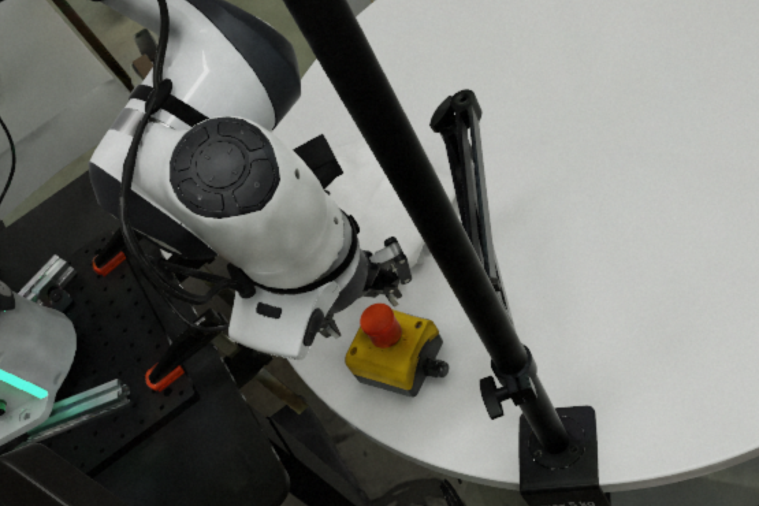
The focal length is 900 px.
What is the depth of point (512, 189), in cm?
109.5
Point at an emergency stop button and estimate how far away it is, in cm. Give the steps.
Pixel: (384, 364)
Opposite edges: (354, 337), (448, 369)
Apparent span = √((448 - 354)² + (369 - 337)²) = 99 px
True span ≈ 10.7 cm
Depth = focal length · true span / apparent span = 900 · 10.7 / 99 = 97.3 cm
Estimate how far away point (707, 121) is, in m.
1.06
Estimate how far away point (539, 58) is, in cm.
120.1
